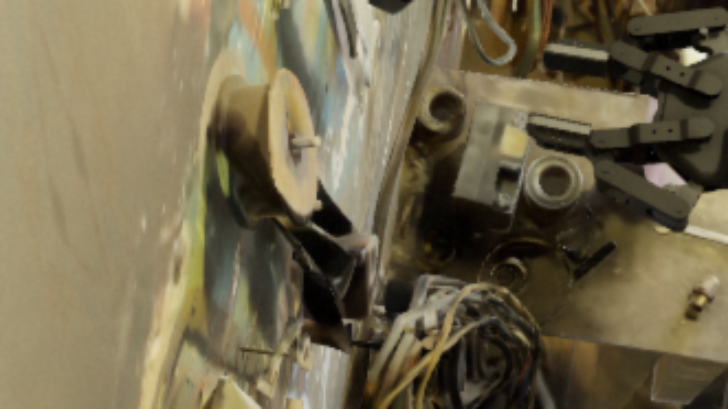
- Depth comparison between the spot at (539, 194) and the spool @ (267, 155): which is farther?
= spot at (539, 194)
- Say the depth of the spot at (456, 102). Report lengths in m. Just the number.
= 1.62
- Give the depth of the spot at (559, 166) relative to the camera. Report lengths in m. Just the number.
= 1.59
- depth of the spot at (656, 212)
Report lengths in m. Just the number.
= 0.80
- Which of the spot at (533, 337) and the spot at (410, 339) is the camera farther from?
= spot at (533, 337)
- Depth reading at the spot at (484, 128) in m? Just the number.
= 1.54
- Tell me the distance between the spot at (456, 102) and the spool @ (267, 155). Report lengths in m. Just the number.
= 0.97
